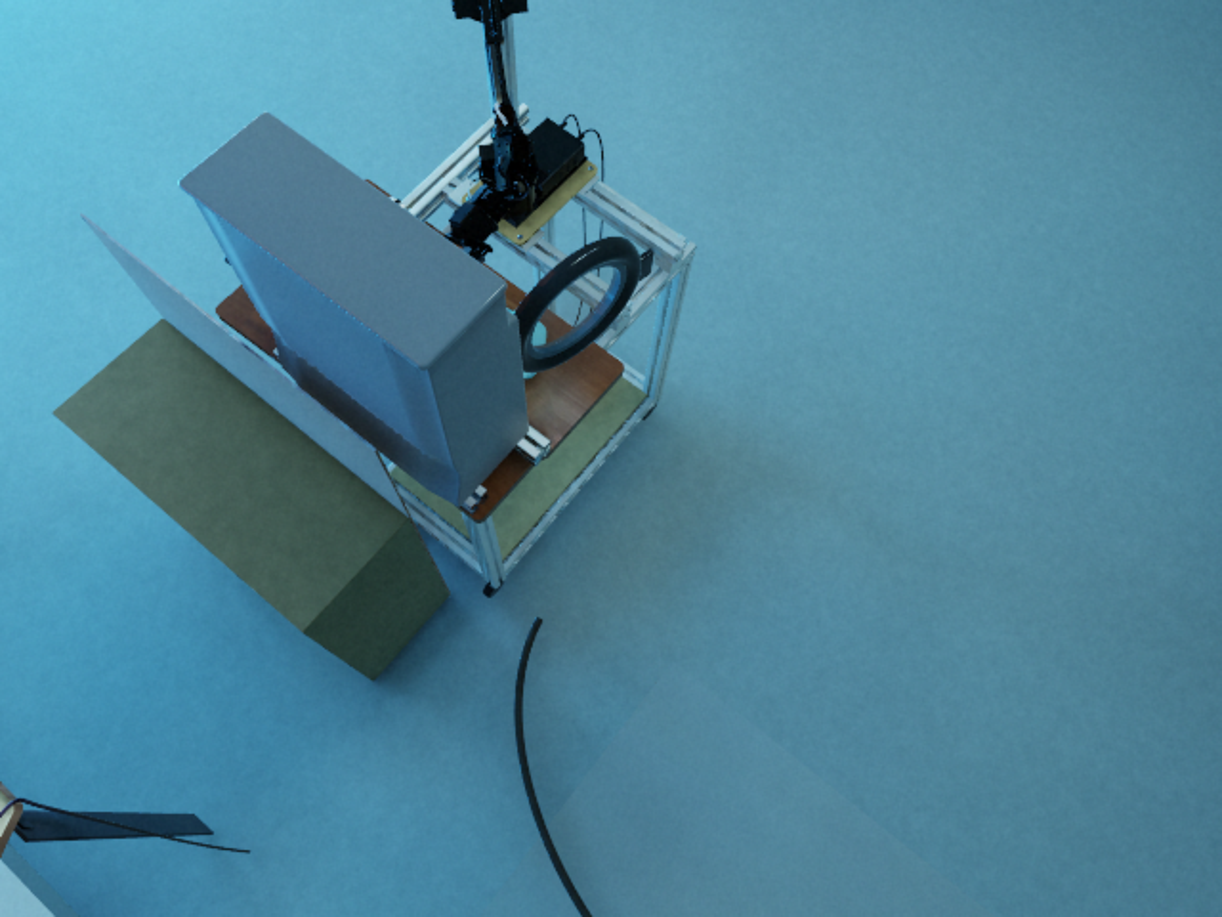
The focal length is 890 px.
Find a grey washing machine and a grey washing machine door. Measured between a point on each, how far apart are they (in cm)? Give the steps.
Grey washing machine: pixel (333, 245), depth ≈ 100.0 cm
Grey washing machine door: pixel (587, 276), depth ≈ 124.9 cm
Gap across the image ≈ 28.0 cm
Depth gap = 124.9 − 100.0 = 24.9 cm
Straight-line distance = √(gap across the image² + depth gap²) = √(28.0² + 24.9²) = 37.5 cm
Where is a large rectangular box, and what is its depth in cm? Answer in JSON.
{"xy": [247, 503], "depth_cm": 154.2}
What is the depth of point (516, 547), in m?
2.029
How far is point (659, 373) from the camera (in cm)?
204.3
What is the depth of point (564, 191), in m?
1.571
